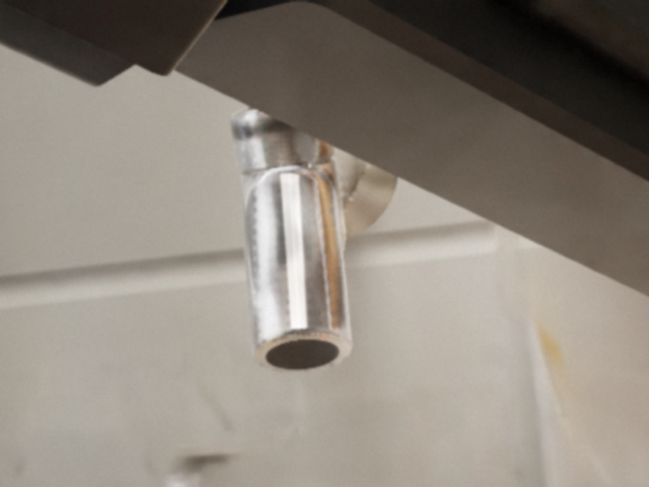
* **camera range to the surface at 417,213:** 46.3 centimetres
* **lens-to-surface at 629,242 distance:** 22.2 centimetres
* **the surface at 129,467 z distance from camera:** 48.3 centimetres
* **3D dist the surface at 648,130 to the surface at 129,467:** 31.9 centimetres
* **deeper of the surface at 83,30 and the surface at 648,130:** the surface at 648,130
